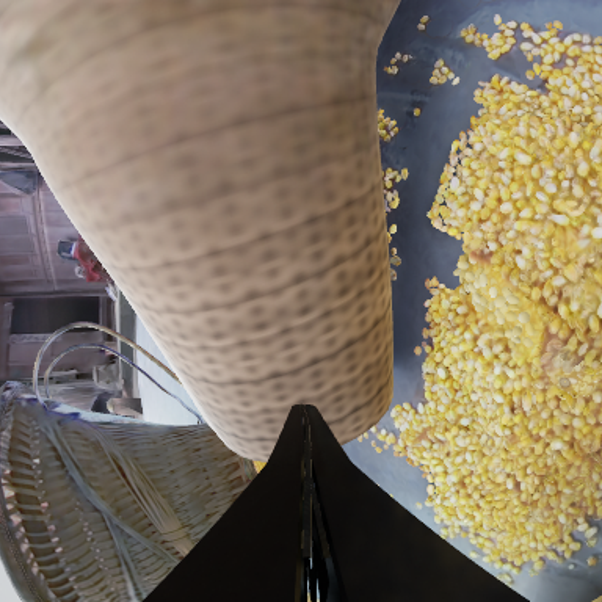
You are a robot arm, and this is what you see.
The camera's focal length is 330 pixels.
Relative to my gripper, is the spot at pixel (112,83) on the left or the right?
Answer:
Left!
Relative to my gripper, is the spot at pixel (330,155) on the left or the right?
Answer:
Right!
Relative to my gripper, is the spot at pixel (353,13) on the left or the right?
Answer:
Right!
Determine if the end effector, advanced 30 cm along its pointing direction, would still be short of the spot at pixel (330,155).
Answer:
no
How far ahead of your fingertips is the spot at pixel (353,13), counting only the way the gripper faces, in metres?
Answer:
I'd say 0.184 m.
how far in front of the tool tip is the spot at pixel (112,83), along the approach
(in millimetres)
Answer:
Roughly 122 mm.
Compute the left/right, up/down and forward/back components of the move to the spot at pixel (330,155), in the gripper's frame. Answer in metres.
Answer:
Go 0.028 m to the right, 0.075 m up and 0.165 m forward.
